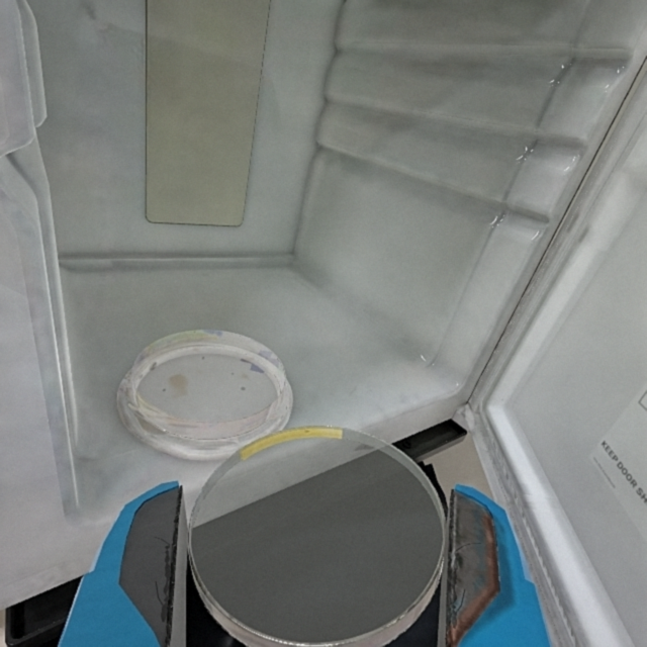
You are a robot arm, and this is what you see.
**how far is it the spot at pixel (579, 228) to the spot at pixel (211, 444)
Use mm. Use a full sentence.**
In the real scene, the spot at pixel (579, 228) and the spot at pixel (211, 444) are separated by 246 mm, point to point.

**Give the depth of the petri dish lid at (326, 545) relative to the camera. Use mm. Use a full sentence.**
Relative to the camera, the petri dish lid at (326, 545) sits at a depth of 123 mm.

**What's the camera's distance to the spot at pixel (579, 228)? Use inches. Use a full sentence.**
Relative to the camera, the spot at pixel (579, 228) sits at a depth of 9.0 in.

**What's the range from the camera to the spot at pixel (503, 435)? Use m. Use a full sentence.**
The depth of the spot at pixel (503, 435) is 0.253 m.

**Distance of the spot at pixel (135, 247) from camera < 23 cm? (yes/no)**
No

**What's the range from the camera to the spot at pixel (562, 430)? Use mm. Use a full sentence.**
The distance between the lens and the spot at pixel (562, 430) is 210 mm.

